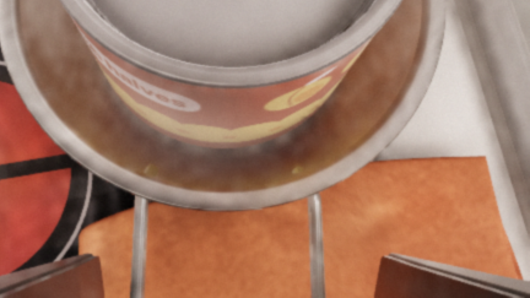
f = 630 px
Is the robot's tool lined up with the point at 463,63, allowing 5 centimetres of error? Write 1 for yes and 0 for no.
0
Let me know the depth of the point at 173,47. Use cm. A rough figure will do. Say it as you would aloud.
ten centimetres
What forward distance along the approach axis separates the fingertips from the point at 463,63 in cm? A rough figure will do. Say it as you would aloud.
six centimetres
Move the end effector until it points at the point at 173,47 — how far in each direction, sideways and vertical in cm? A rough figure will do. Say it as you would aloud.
one centimetre left, four centimetres up
